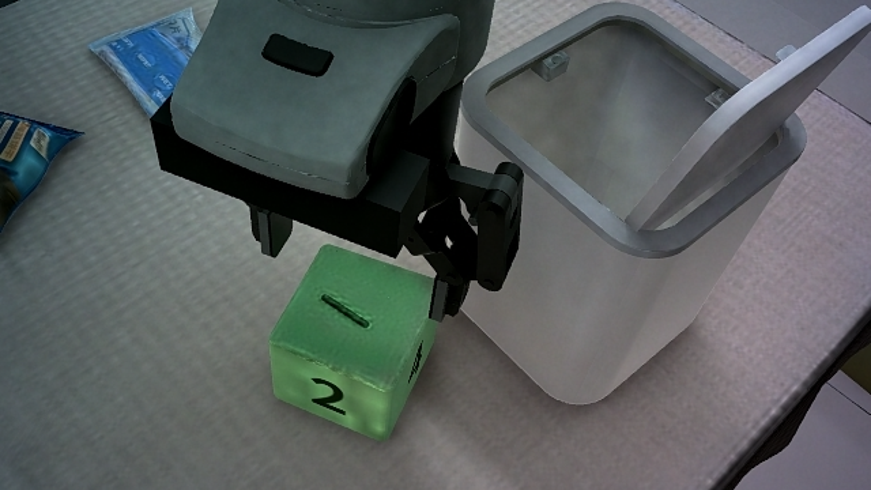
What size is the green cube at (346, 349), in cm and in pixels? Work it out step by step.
Real span ~ 9.5 cm
Opposite edges: (319, 416), (384, 261)
Span in the image = sqrt((384 - 319)**2 + (416 - 261)**2) = 168 px
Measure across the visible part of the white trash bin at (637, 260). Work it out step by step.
Real span ~ 16.0 cm
Opposite edges: (494, 61), (751, 228)
Span in the image = sqrt((751 - 494)**2 + (228 - 61)**2) = 306 px
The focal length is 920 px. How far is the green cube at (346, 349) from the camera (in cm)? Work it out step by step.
Depth = focal length * real span / span in the image = 920 * 9.5 / 168 = 52.0 cm
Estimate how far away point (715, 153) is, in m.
0.38
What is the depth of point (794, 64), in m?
0.36
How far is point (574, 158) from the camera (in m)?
0.61
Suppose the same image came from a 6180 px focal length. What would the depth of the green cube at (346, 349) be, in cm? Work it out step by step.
Depth = focal length * real span / span in the image = 6180 * 9.5 / 168 = 349.5 cm
